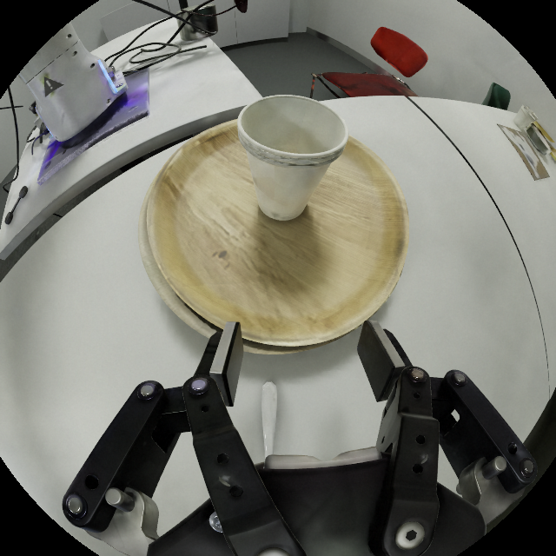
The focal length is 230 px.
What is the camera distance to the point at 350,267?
19.7cm

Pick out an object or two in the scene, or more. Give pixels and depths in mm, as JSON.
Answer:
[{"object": "white plastic spoon", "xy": [269, 405], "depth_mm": 187}, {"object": "brown plate", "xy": [182, 312], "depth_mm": 164}, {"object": "white cup", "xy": [278, 158], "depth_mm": 116}]

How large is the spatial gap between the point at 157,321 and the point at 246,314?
10.5cm

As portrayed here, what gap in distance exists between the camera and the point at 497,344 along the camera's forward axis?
209 mm

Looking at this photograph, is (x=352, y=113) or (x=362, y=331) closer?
(x=362, y=331)

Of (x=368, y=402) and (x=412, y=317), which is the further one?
(x=412, y=317)

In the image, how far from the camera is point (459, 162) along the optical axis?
279 millimetres

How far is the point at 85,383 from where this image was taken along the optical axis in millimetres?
188

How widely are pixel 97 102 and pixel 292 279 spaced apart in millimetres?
417

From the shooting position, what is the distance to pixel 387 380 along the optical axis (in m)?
0.077

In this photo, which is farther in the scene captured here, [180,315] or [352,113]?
[352,113]

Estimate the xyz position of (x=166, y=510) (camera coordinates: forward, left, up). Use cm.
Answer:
(15.2, 14.1, -29.3)

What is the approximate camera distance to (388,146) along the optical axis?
10.75 inches

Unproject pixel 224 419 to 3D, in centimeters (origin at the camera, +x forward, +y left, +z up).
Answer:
(5.5, 1.5, -4.0)

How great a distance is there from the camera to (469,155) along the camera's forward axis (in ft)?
0.940

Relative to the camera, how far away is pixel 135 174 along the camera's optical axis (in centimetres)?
25.2

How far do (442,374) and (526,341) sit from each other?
230mm

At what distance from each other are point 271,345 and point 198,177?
177 millimetres
